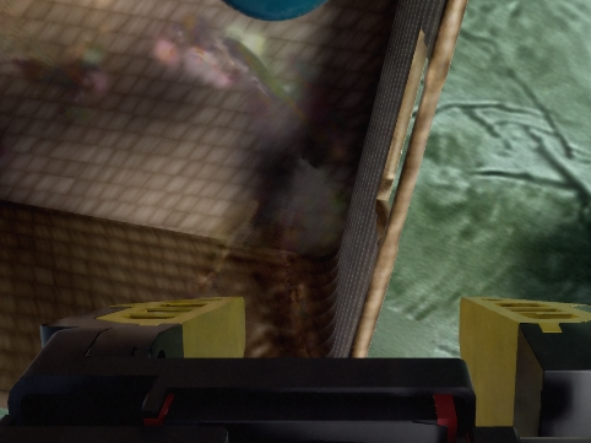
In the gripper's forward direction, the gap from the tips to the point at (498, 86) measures 19 cm.
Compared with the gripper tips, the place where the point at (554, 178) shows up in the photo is higher.
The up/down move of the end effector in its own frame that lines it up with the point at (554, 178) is 2 cm down.
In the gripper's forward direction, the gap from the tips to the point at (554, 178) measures 20 cm.
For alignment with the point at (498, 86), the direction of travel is right.
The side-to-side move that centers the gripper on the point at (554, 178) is 11 cm right.
